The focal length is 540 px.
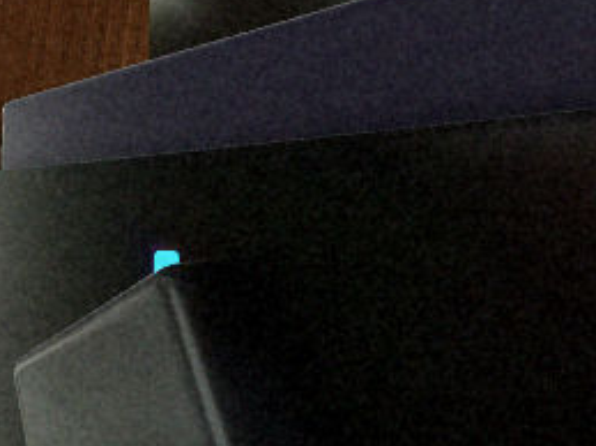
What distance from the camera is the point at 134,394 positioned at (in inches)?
6.77

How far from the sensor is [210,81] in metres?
0.23

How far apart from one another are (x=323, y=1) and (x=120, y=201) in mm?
232

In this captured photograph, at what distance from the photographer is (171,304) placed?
162 mm

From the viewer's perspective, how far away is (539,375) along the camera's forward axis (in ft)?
0.52

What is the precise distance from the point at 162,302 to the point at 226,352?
24 mm

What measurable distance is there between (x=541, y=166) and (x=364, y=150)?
49 millimetres

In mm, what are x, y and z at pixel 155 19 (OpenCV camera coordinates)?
(-141, -199, 496)

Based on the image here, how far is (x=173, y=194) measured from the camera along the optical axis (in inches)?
9.13

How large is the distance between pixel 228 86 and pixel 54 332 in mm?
170

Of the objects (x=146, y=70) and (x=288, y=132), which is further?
(x=146, y=70)

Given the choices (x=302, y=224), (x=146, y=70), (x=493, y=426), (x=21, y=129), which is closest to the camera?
(x=493, y=426)

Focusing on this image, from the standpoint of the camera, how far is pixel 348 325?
0.19 m

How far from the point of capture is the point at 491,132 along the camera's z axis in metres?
0.16

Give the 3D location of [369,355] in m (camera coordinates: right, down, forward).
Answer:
(0.019, 0.040, 0.185)

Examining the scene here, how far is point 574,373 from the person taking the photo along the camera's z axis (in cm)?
15.6

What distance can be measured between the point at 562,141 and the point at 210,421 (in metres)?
0.12

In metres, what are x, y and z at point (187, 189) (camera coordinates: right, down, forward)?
(-0.049, -0.014, 0.227)

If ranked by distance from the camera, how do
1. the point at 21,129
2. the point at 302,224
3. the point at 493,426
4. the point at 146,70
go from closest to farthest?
the point at 493,426 < the point at 302,224 < the point at 146,70 < the point at 21,129

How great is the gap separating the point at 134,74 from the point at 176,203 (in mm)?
78

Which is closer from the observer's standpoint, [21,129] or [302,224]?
[302,224]

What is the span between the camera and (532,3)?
163mm

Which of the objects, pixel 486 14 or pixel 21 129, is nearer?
pixel 486 14
